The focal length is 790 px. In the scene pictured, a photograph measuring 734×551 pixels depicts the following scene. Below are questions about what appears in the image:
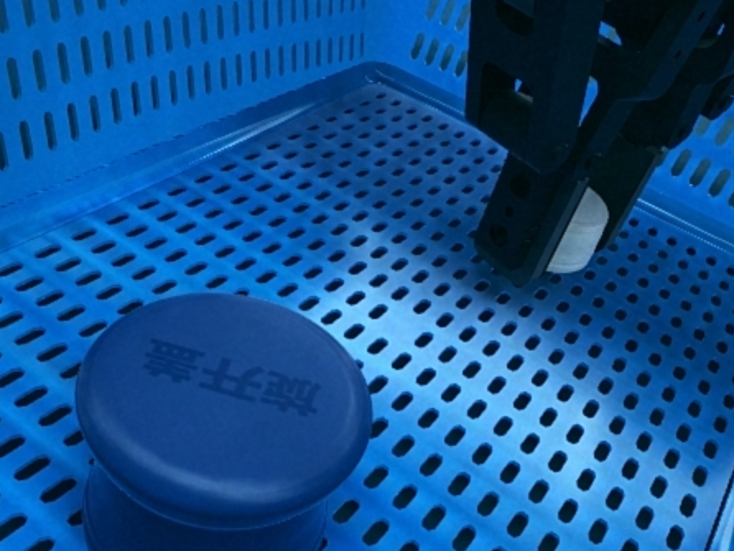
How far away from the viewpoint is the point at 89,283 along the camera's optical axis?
7.85 inches

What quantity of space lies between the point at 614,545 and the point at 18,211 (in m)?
0.17

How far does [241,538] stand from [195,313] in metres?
0.04

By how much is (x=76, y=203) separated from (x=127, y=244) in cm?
2.2

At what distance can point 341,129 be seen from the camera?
299mm

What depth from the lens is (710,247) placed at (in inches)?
11.55

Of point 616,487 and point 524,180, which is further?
point 524,180

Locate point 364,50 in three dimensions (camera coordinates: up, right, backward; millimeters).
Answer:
(94, -1, -335)

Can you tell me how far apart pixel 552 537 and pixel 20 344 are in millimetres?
131

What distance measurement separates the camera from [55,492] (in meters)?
0.16

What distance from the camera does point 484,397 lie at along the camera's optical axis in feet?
0.66

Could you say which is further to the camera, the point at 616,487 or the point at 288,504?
the point at 616,487

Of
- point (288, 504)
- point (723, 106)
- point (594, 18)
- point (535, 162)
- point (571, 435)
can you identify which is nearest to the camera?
point (288, 504)

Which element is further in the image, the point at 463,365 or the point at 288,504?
the point at 463,365

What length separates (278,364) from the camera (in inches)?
5.45

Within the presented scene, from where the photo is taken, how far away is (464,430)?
19.1 cm

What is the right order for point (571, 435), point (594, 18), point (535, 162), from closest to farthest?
point (594, 18)
point (535, 162)
point (571, 435)

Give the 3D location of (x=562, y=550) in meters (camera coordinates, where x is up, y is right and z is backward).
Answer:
(-0.059, 0.042, -0.170)

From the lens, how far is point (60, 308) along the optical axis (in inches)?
7.48

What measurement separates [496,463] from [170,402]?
0.291 ft

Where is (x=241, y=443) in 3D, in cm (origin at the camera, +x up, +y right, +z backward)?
(-2.6, -2.0, -12.3)

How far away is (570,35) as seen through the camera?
0.16 metres

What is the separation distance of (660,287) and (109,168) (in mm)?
179
